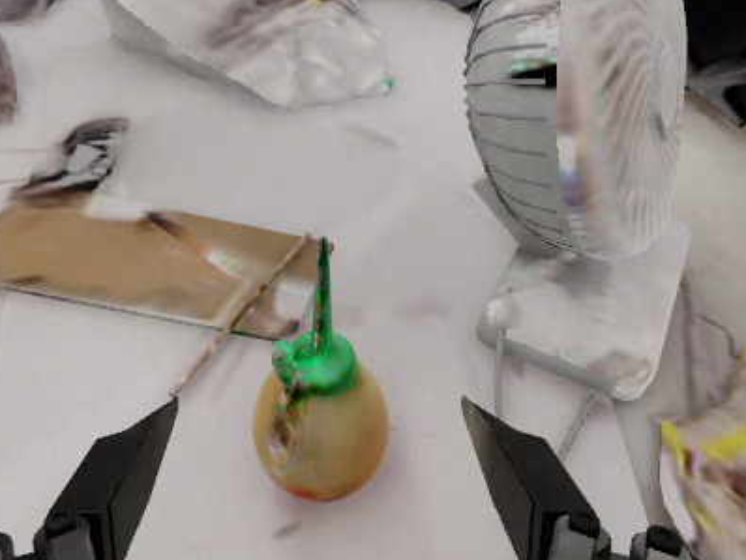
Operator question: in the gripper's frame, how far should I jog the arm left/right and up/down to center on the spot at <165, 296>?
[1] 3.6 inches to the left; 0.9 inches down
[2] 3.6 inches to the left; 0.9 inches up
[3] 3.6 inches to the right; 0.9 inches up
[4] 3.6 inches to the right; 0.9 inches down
1
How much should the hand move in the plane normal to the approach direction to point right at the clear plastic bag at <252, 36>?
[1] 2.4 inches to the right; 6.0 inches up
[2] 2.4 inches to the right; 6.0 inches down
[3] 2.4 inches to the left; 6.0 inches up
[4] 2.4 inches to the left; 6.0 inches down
3
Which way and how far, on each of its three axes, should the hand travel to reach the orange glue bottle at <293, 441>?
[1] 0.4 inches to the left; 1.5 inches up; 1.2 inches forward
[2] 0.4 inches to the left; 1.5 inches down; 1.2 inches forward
2
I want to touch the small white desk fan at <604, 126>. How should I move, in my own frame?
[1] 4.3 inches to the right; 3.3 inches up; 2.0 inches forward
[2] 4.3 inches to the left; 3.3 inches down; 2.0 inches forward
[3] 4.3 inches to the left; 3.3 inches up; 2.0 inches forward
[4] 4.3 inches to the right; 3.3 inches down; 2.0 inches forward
1
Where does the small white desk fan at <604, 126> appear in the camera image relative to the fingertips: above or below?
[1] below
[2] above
2
